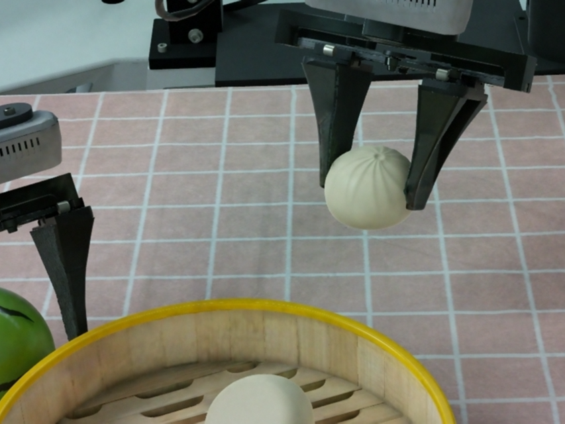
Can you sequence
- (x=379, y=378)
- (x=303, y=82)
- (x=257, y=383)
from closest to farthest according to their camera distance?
1. (x=257, y=383)
2. (x=379, y=378)
3. (x=303, y=82)

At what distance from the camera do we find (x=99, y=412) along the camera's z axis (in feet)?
2.328

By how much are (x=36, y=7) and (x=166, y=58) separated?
6.85 inches

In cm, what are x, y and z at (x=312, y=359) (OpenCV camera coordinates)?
(1.5, 7.6, 72.7)

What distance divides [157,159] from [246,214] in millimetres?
92

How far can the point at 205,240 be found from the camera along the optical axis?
0.880 meters

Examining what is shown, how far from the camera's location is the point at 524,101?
1014 mm

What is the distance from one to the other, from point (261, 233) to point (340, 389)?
0.623ft

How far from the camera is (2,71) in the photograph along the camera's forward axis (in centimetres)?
112.8

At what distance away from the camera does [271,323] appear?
72.2 cm

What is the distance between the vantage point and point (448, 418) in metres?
0.637

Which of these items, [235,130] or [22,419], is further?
[235,130]

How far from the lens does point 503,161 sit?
945 mm

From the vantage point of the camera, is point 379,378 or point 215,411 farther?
point 379,378

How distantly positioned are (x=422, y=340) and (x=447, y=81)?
0.499 ft

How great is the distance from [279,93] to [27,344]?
385 mm

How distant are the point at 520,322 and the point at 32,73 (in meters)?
0.498

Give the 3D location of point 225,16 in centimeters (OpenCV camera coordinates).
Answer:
(-4.7, -16.2, 115.7)

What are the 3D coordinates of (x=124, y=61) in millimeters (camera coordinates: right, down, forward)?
(-128, -122, 1144)

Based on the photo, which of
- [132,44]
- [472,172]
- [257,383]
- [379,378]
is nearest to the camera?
[257,383]

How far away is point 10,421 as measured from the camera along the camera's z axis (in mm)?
667

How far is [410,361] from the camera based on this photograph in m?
0.671

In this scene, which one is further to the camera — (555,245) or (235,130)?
(235,130)
